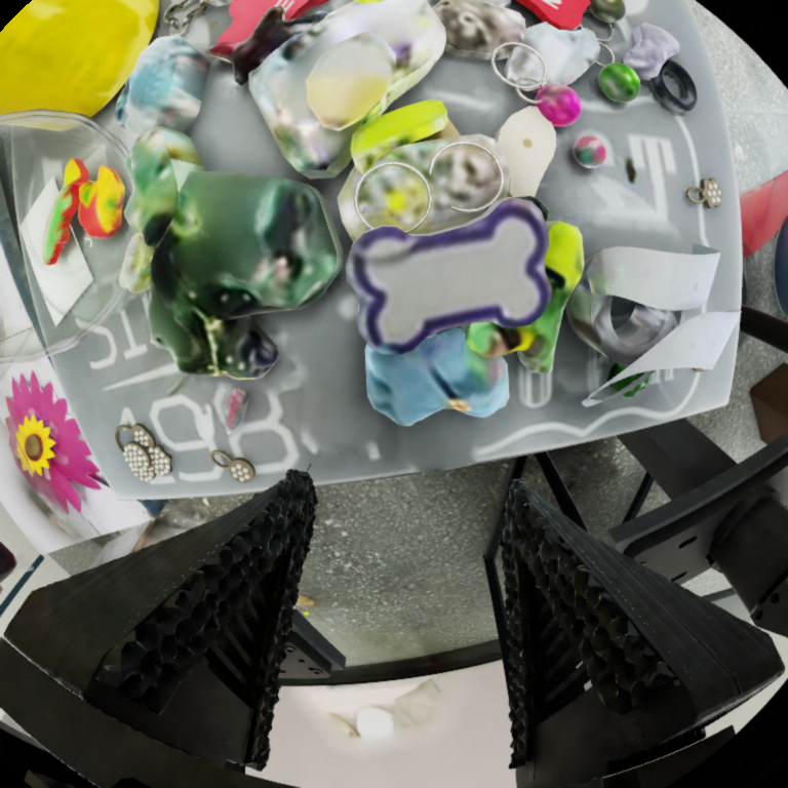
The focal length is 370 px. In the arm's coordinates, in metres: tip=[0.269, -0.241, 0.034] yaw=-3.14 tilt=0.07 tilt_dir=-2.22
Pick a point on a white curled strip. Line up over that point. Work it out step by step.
White curled strip: at (631, 270)
Where the gripper would land: (407, 416)
Error right in the image ≈ 0.058 m
Error up in the image ≈ 0.064 m
Image right, in the arm's axes = (cos(yaw), sin(yaw)) = (cos(-3.14), sin(-3.14)) = (-1.000, -0.002)
Image up, in the arm's axes = (-sin(yaw), cos(yaw)) = (0.002, -1.000)
Move = error right * image right + error up * image up = 0.058 * (-1.000, -0.002) + 0.064 * (0.002, -1.000) = (-0.058, -0.064) m
New position = tip + move = (0.269, -0.241) + (-0.058, -0.064) = (0.211, -0.305) m
Distance to move = sqrt((-0.058)^2 + (-0.064)^2) = 0.086 m
Lined up before moving (within 0.02 m)? 0.086 >= 0.02, so no
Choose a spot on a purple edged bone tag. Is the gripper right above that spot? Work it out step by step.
Purple edged bone tag: at (389, 268)
Where the gripper would land: (407, 416)
Error right in the image ≈ -0.007 m
Error up in the image ≈ 0.058 m
Image right, in the arm's axes = (cos(yaw), sin(yaw)) = (cos(-3.14), sin(-3.14)) = (-1.000, -0.002)
Image up, in the arm's axes = (-sin(yaw), cos(yaw)) = (0.002, -1.000)
Move = error right * image right + error up * image up = -0.007 * (-1.000, -0.002) + 0.058 * (0.002, -1.000) = (0.007, -0.058) m
New position = tip + move = (0.269, -0.241) + (0.007, -0.058) = (0.276, -0.299) m
Distance to move = sqrt(0.007^2 + (-0.058)^2) = 0.058 m
Lined up (within 0.02 m)? 0.058 >= 0.02, so no
